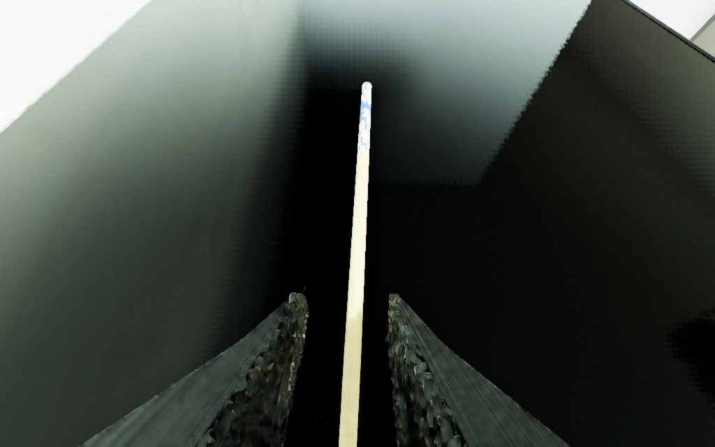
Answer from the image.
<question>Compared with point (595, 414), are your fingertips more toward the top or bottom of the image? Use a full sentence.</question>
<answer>The fingertips are nearer the top of the image than point (595, 414).</answer>
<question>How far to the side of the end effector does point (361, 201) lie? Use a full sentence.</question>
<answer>The arm's lateral step to align the jaws with point (361, 201) is 0.2 inches right.</answer>
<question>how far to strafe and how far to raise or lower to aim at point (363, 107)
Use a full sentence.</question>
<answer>In the wrist camera view, aligning the jaws with point (363, 107) takes a move of 0.3 inches right and 2.6 inches up.</answer>
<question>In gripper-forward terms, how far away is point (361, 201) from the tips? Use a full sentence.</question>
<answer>Moving straight along its axis, the tool tip reaches the level of point (361, 201) after 1.9 inches.</answer>
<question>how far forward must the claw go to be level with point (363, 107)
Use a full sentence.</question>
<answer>Looking down the gripper's axis, the fingertips are behind point (363, 107) by 4.6 inches.</answer>
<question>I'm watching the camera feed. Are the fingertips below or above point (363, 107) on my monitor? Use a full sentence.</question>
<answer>In the picture, the fingertips are below point (363, 107).</answer>
